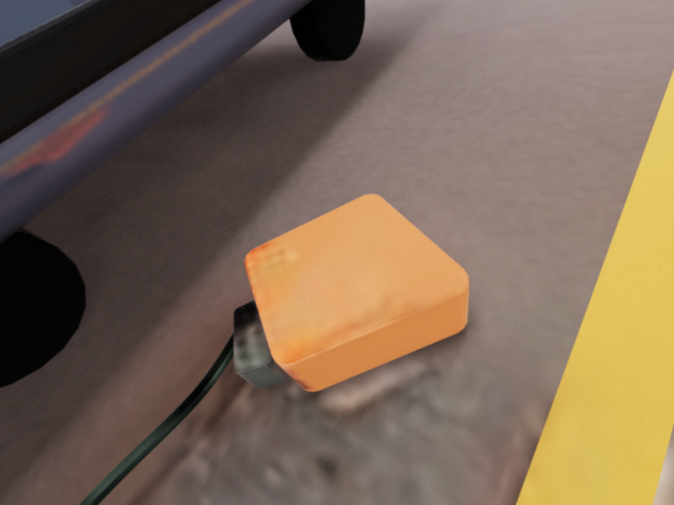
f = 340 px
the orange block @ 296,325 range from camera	17.1 centimetres.
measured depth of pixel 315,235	20.8 centimetres.
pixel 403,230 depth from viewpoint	19.2 centimetres.
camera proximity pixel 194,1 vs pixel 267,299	Pixel 267,299.
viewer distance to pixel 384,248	18.8 centimetres.
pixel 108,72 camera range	19.0 centimetres.
